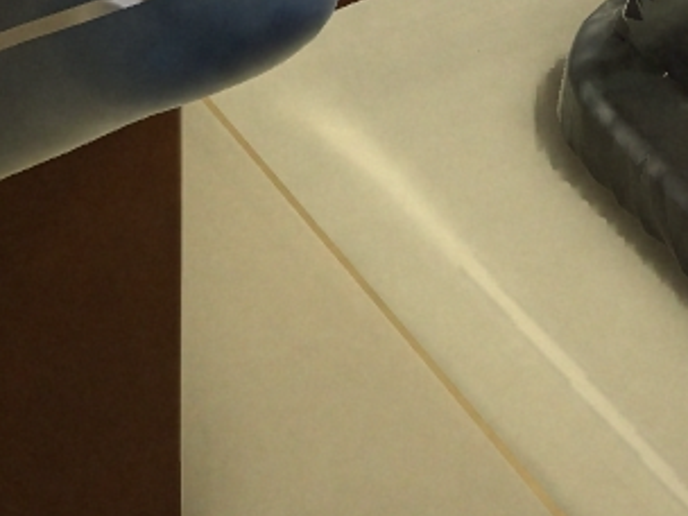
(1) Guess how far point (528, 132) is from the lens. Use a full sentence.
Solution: The depth of point (528, 132) is 0.959 metres.
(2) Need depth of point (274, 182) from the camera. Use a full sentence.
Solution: The distance from the camera to point (274, 182) is 0.928 metres.
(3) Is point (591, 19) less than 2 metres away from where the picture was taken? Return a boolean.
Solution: true
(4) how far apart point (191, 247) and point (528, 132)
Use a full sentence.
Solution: The distance from point (191, 247) to point (528, 132) is 0.064 metres.
